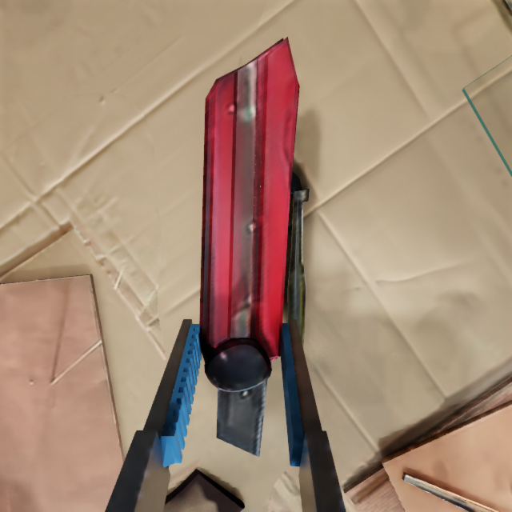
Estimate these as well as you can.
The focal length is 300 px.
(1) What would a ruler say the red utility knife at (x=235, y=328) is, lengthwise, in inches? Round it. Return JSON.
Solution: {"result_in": 6}
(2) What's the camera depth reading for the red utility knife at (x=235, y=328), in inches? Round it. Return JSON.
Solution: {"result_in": 5}
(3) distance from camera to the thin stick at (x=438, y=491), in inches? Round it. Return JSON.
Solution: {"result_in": 9}
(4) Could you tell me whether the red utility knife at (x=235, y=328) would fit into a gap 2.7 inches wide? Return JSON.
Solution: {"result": true}
